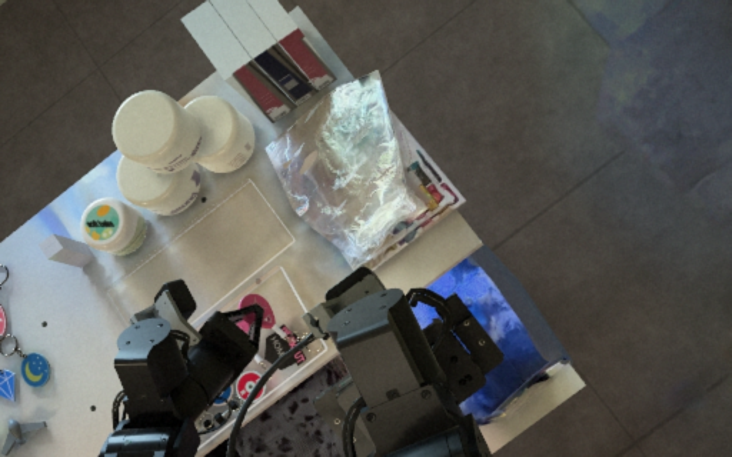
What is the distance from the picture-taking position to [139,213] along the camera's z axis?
1.186m

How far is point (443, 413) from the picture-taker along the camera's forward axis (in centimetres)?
55.4

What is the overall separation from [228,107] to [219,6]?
13.7cm

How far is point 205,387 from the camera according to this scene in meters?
0.954

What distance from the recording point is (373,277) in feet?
2.203

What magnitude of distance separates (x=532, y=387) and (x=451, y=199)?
1.405 feet

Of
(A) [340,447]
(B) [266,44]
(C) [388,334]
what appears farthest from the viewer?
(A) [340,447]

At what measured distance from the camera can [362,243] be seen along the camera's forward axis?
109.3cm

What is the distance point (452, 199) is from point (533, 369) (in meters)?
0.376

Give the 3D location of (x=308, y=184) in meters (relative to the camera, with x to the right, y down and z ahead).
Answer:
(-0.075, -0.057, 1.143)

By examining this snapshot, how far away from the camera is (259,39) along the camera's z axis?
1.016 meters

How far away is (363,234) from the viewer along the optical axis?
108.9cm

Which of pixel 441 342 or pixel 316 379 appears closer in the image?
pixel 441 342

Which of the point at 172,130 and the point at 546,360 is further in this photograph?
the point at 546,360

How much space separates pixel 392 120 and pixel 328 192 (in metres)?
0.124

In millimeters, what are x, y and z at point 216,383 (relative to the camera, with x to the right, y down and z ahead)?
(-164, 171, 970)

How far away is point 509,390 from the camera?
4.418 ft
